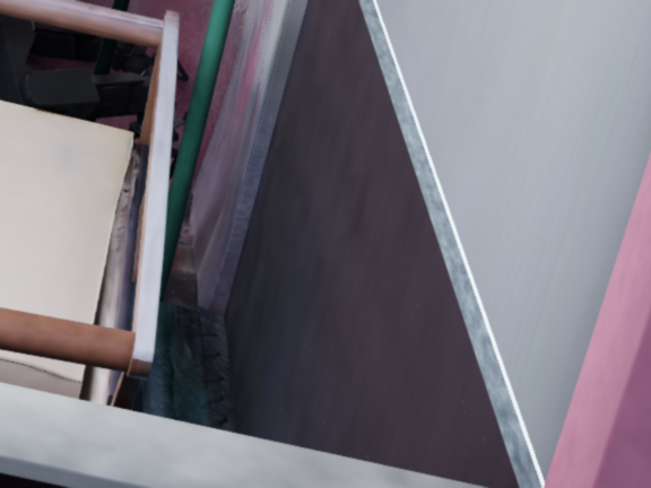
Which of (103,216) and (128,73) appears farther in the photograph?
(128,73)

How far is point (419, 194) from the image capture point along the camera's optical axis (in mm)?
3155

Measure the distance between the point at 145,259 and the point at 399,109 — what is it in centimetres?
44.9

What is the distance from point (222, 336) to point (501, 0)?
1753mm

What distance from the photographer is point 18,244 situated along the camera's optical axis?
371.8cm

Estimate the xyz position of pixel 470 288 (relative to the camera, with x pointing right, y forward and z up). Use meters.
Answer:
(0.184, 2.880, -0.057)

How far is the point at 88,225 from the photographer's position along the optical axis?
387.5cm

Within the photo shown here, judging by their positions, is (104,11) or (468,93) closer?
(468,93)

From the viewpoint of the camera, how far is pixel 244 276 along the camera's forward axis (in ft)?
14.885

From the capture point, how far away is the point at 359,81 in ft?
12.284

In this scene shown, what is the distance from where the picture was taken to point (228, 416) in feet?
14.106

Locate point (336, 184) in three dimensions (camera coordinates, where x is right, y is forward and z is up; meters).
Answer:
(0.018, 3.773, 0.099)

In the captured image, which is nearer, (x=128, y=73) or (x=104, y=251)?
(x=104, y=251)

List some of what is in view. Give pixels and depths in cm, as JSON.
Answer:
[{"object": "long green pole", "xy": [185, 170], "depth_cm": 453.5}]

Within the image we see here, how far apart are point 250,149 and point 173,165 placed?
191mm

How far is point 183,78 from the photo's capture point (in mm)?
5175

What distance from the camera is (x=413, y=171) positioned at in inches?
126.99

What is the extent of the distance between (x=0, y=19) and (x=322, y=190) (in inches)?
36.13
